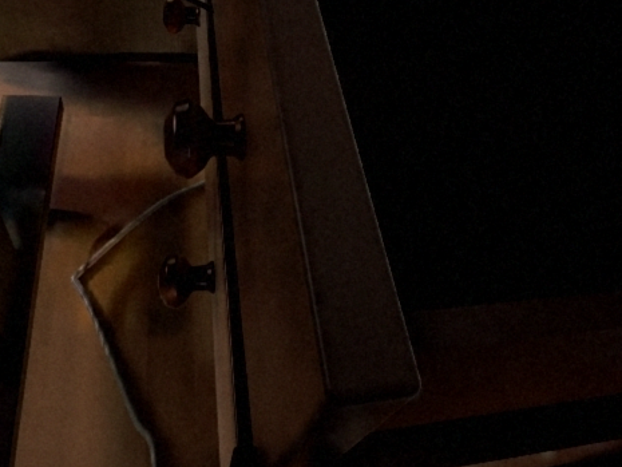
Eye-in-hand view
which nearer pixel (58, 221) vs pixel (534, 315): pixel (534, 315)
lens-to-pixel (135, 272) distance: 30.1 inches
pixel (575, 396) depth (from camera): 7.7 inches
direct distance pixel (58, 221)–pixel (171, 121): 27.3 inches
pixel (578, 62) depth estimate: 11.6 inches
